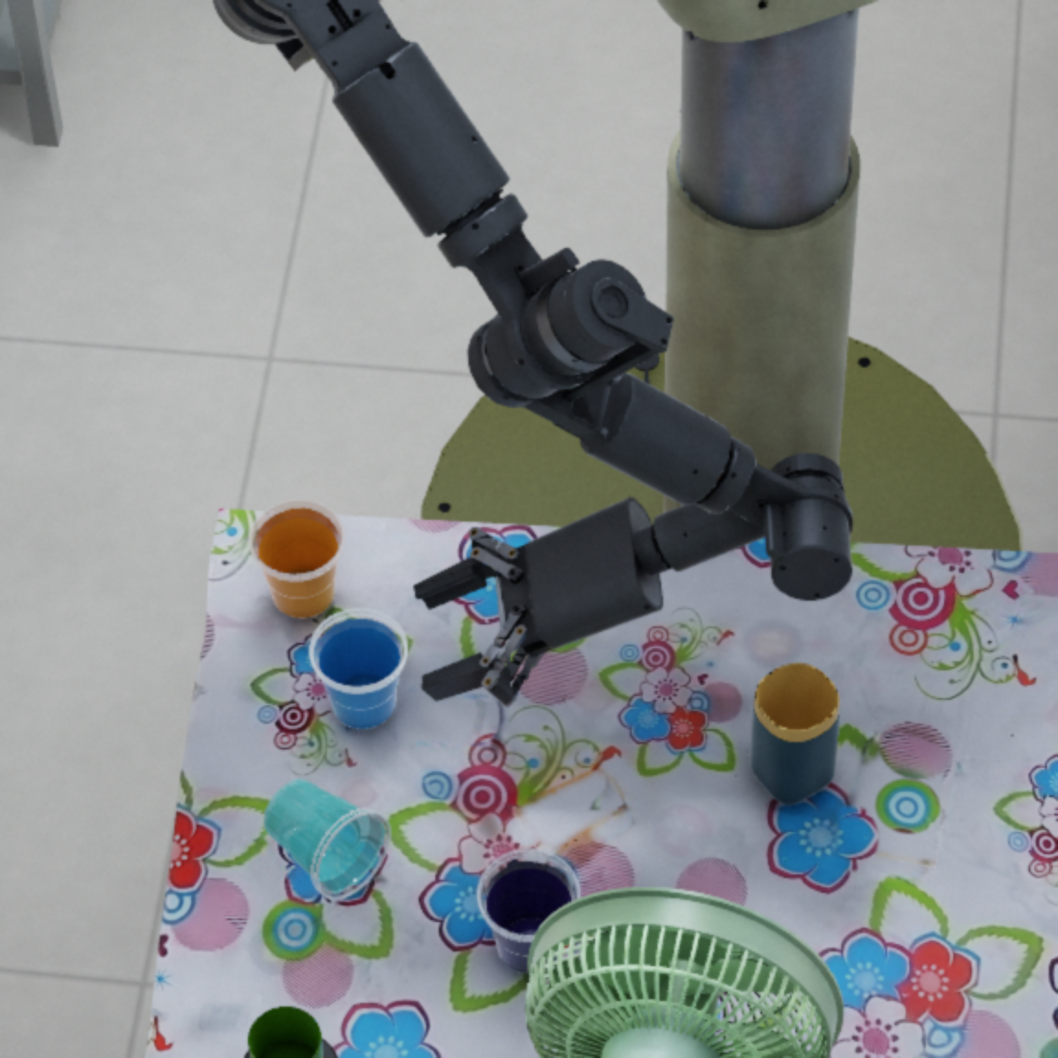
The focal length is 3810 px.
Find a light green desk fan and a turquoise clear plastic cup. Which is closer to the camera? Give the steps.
Light green desk fan: pixel (660, 935), depth: about 256.2 cm
Turquoise clear plastic cup: pixel (305, 810), depth: about 294.9 cm
Comparison: 256.2 < 294.9
Answer: light green desk fan
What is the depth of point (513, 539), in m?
3.168
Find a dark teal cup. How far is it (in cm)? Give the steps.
Position in the image: (792, 719)
Opposite edges: (751, 733), (839, 733)
Span in pixels = 839 - 751 = 88 px
True span: about 6.8 cm
Depth = focal length * true span / span in pixels = 3810 * 6.8 / 88 = 294.4 cm
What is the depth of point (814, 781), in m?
2.978
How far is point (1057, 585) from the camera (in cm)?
310.9
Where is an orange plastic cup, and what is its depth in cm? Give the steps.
Position in the image: (291, 561)
Opposite edges: (280, 503), (328, 607)
Span in pixels = sqrt((328 - 280)^2 + (607 - 503)^2) = 115 px
True span: about 9.7 cm
Depth = focal length * true span / span in pixels = 3810 * 9.7 / 115 = 321.4 cm
